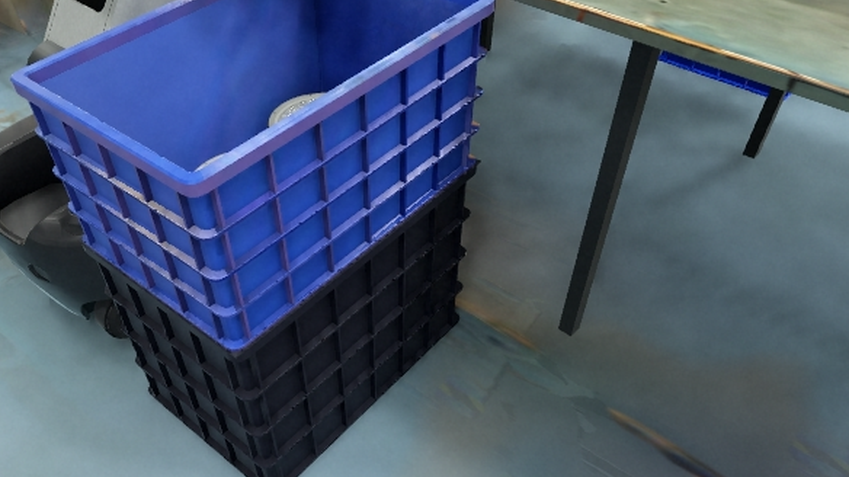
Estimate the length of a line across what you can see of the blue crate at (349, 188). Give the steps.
Actual size ≈ 73.0 cm
Edge pixels: (83, 231), (484, 48)
Size in the image = √((484 − 83)² + (231 − 48)²) = 441 px
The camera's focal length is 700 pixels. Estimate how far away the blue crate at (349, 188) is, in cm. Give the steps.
Distance from the camera = focal length × actual size / size in the image = 700 × 73.0 / 441 = 115.9 cm
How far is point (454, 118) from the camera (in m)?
1.231
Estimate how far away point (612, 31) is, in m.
1.021
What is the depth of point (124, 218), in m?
1.038
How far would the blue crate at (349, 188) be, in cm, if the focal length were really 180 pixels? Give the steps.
Distance from the camera = focal length × actual size / size in the image = 180 × 73.0 / 441 = 29.8 cm
